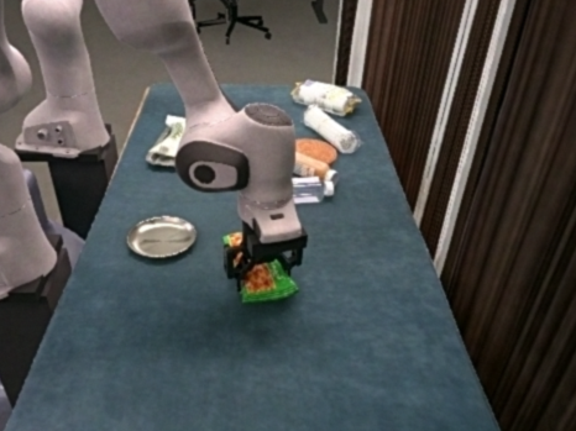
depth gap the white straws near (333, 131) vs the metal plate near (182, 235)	13.5 in
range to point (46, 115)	52.4 in
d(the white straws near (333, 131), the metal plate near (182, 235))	21.7 in
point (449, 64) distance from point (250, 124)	33.2 in
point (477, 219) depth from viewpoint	40.0 in
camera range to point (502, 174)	36.8 in
